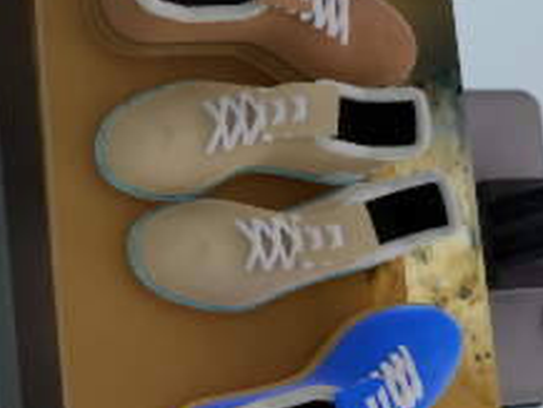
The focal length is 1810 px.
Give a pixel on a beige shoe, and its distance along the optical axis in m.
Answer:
(216,146), 1.358 m

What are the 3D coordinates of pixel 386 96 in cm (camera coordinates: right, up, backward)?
(8.8, 8.2, -140.6)

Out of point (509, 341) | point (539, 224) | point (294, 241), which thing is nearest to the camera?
point (294, 241)

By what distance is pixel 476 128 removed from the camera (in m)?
2.708

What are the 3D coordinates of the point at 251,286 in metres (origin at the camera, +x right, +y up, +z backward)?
(-0.015, -0.062, -1.368)

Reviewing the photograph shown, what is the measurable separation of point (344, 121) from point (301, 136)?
10.3 cm

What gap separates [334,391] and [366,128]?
0.249 meters

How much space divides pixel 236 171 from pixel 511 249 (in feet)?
3.868

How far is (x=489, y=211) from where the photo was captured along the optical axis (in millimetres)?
2582

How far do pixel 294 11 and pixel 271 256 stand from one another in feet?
0.604

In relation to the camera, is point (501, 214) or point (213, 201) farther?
point (501, 214)

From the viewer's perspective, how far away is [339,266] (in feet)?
4.539

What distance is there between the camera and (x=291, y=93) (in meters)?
1.358

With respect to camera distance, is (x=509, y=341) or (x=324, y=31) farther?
(x=509, y=341)

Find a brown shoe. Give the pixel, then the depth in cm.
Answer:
[221,18], 134.2 cm

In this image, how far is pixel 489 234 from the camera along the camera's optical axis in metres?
2.587

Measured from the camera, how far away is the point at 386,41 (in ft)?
4.695

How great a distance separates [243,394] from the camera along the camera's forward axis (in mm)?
1382

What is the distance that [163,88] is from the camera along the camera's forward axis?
1399 mm
